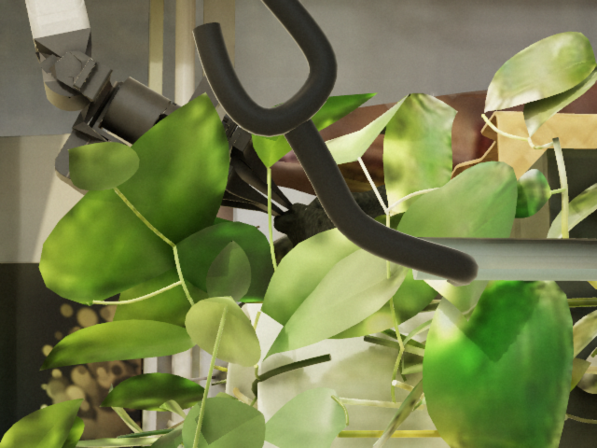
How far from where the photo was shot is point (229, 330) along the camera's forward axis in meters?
1.200

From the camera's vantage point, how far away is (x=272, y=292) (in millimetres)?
1360

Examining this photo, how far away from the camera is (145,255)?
4.828 ft

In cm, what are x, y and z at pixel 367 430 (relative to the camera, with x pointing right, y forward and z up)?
(4.7, 132.2, -14.0)

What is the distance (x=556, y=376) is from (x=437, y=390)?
72mm

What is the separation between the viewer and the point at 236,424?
3.864 ft

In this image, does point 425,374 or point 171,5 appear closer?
point 425,374

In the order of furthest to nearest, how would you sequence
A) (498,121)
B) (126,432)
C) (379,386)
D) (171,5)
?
1. (171,5)
2. (126,432)
3. (498,121)
4. (379,386)

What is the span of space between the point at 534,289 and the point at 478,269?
12.1 centimetres

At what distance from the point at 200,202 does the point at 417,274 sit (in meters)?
0.379

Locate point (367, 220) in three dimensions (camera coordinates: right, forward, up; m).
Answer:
(0.038, 1.082, 0.002)

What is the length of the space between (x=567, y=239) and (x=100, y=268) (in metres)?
0.438

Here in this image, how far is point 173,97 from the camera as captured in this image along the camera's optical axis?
3.595 metres

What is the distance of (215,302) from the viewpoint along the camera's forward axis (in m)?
1.183

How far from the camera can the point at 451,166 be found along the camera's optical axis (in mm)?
1389

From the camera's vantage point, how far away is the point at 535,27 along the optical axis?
145.07 inches

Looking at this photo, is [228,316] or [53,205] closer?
[228,316]

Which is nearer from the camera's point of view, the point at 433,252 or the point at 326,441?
the point at 433,252

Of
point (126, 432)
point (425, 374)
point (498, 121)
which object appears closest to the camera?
point (425, 374)

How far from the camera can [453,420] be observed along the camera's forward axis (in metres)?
1.154

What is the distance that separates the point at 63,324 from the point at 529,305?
6.689 feet

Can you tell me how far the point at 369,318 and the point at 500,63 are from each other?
2.335m

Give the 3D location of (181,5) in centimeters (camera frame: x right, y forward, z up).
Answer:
(-19.8, 330.7, 37.0)
